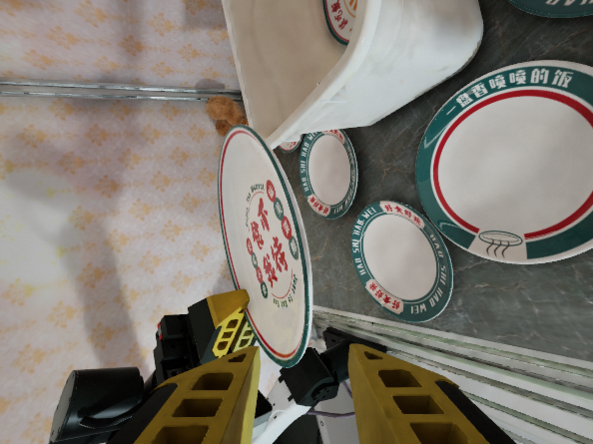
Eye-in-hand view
Question: From the camera's point of view, how much farther is the spot at 220,31 than the spot at 258,90? Use a full sentence.
Answer: The range offset of the spot at 220,31 beyond the spot at 258,90 is 281 millimetres.

Question: Find out if the white plate at 271,250 is farther than 130 millimetres from the camera
Reply YES or NO.
Answer: YES.

Question: Estimate the camera's range to the spot at 254,192. Use a full sentence.
Answer: The distance between the lens and the spot at 254,192 is 217 millimetres.

Question: Please determine how far apart the white plate at 271,250 and the spot at 220,31 are. Use a full sentence.
Answer: The white plate at 271,250 and the spot at 220,31 sit about 662 millimetres from each other.

Question: How far is the spot at 456,122 from me, looking through this camera? Use a full sentence.
Answer: The depth of the spot at 456,122 is 281 millimetres.

Question: Is the spot at 132,45 more than 300 millimetres from where the picture was taken? Reply YES or NO.
Answer: YES.

Question: The spot at 138,397 closer than the spot at 71,229? Reply YES or NO.
Answer: YES.

Question: Using depth, how far is the spot at 138,397 from the spot at 254,192? Use a full sentence.
Answer: The direct distance between the spot at 138,397 and the spot at 254,192 works out to 251 millimetres.

